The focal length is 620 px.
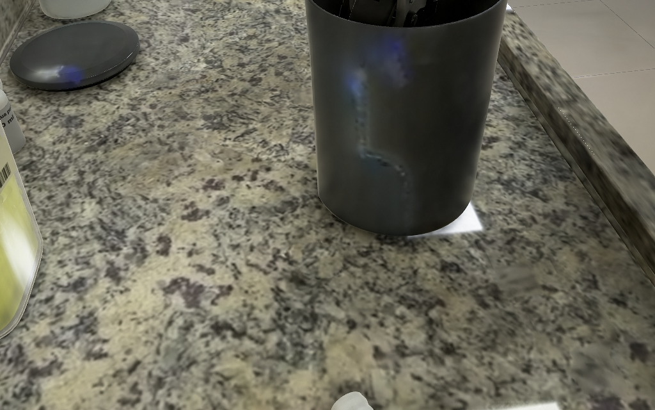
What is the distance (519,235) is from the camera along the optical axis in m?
0.444

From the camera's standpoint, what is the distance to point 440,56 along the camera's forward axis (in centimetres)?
35.8

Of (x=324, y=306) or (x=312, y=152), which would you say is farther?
(x=312, y=152)

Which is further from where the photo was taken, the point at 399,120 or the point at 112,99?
the point at 112,99

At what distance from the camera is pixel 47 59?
2.087 ft

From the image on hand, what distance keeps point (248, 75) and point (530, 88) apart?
27.7 centimetres

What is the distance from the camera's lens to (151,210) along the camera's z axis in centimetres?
48.0

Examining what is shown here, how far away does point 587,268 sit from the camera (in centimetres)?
41.9

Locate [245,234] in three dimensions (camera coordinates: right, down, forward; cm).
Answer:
(-6.1, 2.2, 45.6)

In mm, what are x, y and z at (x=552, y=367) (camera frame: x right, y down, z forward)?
(132, 95, 362)

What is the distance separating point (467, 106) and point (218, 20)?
433 mm

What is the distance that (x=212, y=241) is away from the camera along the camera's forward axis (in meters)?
0.452

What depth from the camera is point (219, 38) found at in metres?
0.696

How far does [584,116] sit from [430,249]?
0.635ft

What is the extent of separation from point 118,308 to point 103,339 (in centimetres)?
2.5

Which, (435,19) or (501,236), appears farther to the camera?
(435,19)

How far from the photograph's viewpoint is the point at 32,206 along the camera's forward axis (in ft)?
1.603
